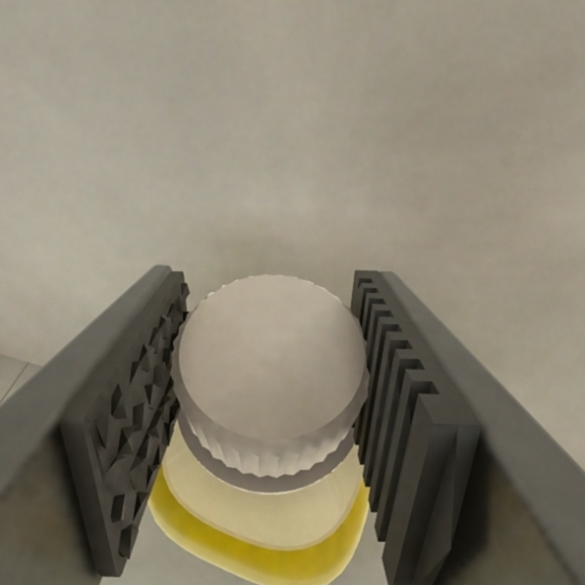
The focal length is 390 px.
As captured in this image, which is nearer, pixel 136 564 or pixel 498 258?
pixel 498 258

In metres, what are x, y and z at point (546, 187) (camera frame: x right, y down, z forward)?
(0.053, -0.022, 0.085)

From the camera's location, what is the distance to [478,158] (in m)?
0.08

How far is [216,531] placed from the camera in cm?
7.5

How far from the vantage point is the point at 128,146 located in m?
0.10

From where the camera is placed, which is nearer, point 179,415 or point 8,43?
point 179,415

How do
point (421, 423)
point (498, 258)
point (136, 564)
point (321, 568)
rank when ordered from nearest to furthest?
point (421, 423), point (321, 568), point (498, 258), point (136, 564)

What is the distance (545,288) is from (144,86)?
11.2 cm

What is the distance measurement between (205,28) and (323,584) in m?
0.12

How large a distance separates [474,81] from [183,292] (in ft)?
0.21

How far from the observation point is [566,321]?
0.11 metres

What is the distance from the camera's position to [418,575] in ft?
0.13

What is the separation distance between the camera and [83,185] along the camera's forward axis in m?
0.12

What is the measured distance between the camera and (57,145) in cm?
11.0

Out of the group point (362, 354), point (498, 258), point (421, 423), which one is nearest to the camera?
point (421, 423)

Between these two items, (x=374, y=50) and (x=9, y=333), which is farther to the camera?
(x=9, y=333)

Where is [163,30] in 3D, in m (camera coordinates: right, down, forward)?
(-0.026, -0.052, 0.079)

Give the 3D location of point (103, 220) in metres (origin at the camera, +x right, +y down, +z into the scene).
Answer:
(-0.065, -0.024, 0.132)

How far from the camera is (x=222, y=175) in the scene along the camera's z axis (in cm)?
10.4

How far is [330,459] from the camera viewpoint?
0.06 m

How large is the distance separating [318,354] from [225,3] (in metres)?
0.07

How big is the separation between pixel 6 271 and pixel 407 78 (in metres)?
0.20

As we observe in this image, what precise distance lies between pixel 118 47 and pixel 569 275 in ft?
0.39
